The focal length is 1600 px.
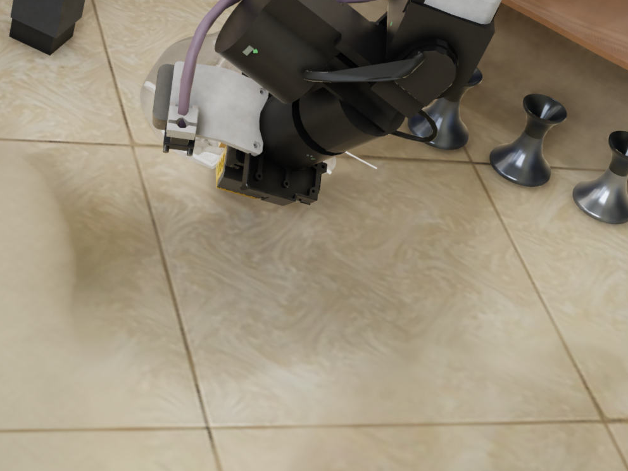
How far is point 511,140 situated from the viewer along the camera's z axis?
4.468 feet

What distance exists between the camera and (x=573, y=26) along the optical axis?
1.318 m

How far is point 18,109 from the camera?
1215mm

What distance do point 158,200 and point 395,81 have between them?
0.806 ft

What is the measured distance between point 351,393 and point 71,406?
0.191 metres

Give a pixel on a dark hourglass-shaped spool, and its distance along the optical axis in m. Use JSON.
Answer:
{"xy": [528, 172], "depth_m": 1.313}

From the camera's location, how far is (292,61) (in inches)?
40.45

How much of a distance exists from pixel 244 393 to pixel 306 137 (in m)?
0.181

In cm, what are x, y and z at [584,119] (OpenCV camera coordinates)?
(24.0, -10.3, 141.9)

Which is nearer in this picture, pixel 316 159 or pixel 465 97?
pixel 316 159

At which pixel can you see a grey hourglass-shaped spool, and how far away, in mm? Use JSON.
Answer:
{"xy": [596, 194], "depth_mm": 1305}

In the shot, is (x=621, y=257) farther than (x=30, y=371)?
Yes

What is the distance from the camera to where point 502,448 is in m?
1.069

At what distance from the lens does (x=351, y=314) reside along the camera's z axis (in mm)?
1134

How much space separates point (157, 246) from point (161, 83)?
0.380 feet

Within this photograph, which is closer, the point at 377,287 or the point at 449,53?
the point at 449,53

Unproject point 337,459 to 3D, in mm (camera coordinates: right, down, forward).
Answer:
(15, 143, 1022)

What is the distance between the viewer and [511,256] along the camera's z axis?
1236 millimetres

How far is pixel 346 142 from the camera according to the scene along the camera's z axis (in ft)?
3.507
